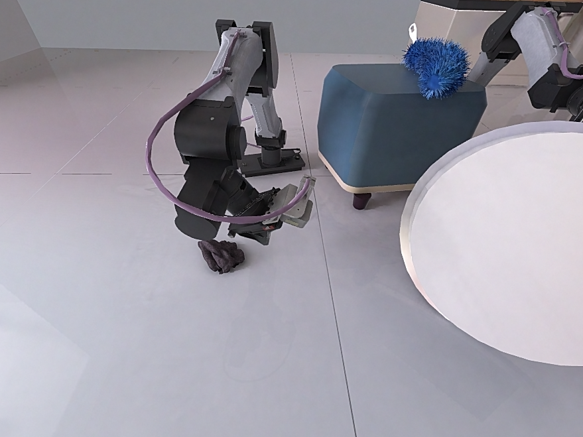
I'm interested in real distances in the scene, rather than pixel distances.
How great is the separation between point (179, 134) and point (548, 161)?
465 mm

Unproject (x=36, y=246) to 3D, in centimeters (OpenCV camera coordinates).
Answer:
(-59.6, 6.5, 60.6)

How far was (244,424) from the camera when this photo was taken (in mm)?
391

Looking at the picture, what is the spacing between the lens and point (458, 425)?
1.334 ft

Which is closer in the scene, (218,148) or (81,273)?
(218,148)

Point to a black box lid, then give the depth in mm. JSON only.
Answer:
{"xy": [457, 0], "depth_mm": 1364}

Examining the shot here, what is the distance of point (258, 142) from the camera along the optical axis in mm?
772

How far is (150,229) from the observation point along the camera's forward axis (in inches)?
26.13

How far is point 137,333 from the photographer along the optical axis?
47.5 cm

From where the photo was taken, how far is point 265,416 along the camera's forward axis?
0.399 m

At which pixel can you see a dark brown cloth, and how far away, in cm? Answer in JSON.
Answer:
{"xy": [218, 258], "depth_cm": 56.6}

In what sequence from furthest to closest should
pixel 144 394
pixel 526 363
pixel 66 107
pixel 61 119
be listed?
pixel 66 107 > pixel 61 119 > pixel 526 363 > pixel 144 394

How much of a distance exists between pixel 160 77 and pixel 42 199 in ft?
3.650

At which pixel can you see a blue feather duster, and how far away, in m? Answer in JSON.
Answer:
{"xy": [438, 70], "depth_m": 0.516}

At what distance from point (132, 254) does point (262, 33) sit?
0.524 m

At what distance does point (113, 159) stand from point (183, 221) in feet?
2.440

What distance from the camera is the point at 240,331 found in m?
0.489

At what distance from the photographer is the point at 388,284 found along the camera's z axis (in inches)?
22.89

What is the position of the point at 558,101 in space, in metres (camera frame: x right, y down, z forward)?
(0.492, -0.216, 0.518)

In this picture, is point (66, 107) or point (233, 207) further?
point (66, 107)
